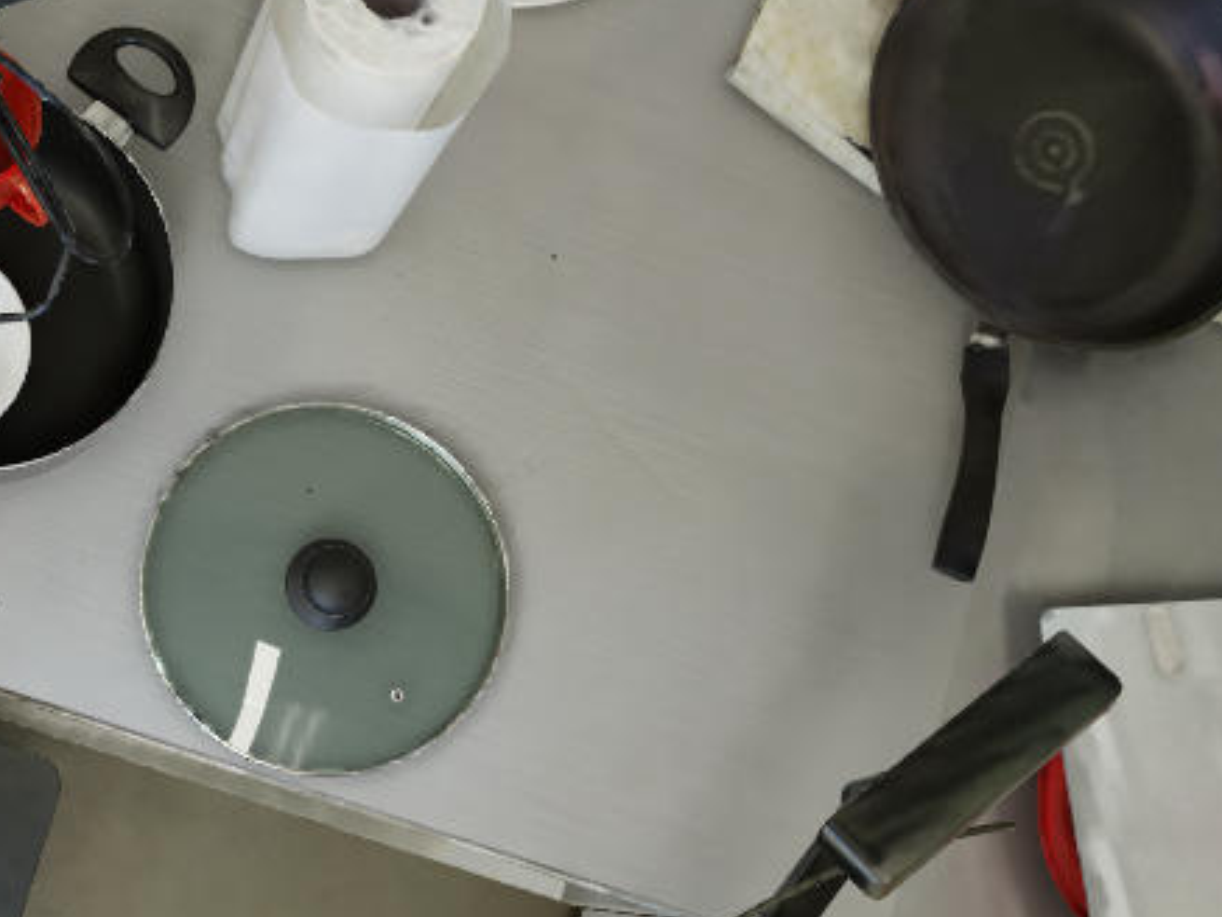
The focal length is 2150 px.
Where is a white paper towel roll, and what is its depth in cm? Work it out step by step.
Location: (409, 32)
Endpoints: (257, 17), (445, 145)
Size in the image = sqrt((445 - 257)^2 + (145 - 17)^2) = 227 px
Actual size: about 13.4 cm
Depth = focal length * actual size / size in the image = 2150 * 13.4 / 227 = 126.9 cm
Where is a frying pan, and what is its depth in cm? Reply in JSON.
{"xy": [1150, 180], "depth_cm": 155.7}
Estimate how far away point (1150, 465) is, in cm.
152.6
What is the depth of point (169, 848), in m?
2.277
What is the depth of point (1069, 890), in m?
1.438
